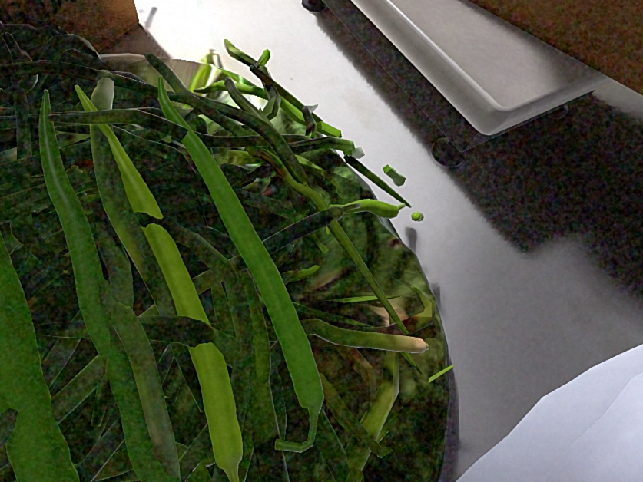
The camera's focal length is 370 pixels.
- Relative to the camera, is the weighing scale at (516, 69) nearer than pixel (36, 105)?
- No.
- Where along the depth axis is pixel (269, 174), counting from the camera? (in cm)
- 32 centimeters.
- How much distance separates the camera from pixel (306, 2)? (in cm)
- 52 centimeters.
